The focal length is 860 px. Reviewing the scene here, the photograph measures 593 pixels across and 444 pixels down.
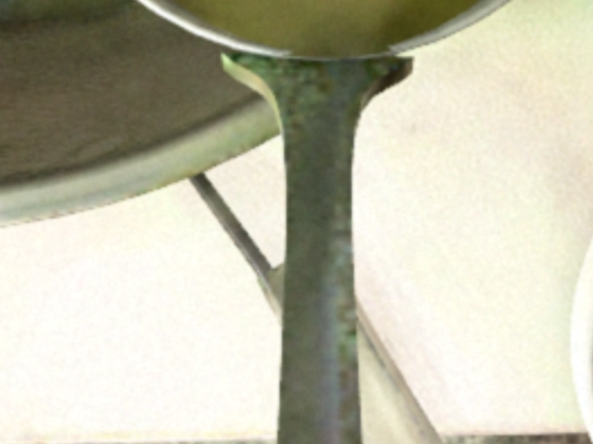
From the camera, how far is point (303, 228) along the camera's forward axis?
0.102 m

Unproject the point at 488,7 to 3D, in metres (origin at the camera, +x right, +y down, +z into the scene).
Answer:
(0.027, -0.030, 0.118)

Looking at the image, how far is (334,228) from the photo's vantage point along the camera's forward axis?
0.336 feet

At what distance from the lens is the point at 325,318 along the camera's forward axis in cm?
9.5

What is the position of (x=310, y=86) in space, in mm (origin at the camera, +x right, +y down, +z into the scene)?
(2, -18, 116)

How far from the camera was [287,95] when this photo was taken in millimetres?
115

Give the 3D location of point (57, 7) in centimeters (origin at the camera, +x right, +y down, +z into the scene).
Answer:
(-6.9, -6.2, 25.2)

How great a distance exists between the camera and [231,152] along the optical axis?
0.603 feet

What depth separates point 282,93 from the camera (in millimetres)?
116

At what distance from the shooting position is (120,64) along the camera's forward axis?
240 millimetres

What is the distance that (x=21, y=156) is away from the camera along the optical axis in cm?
20.4

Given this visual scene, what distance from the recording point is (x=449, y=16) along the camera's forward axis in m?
0.120
